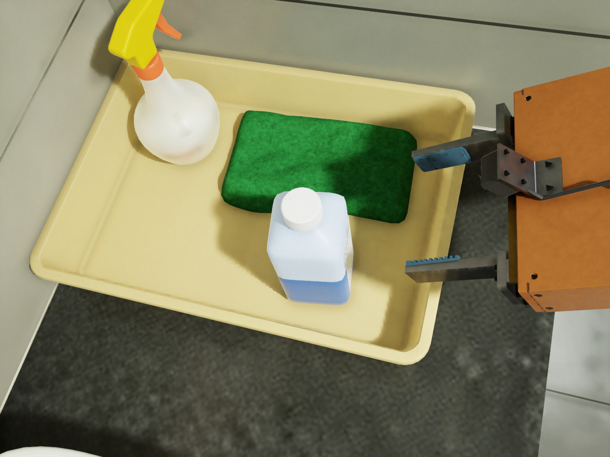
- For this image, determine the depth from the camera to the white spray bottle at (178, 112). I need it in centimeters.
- Approx. 65.8 centimetres
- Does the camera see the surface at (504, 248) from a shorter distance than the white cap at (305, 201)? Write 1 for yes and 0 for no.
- 0
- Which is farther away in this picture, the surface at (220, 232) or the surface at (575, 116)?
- The surface at (220, 232)
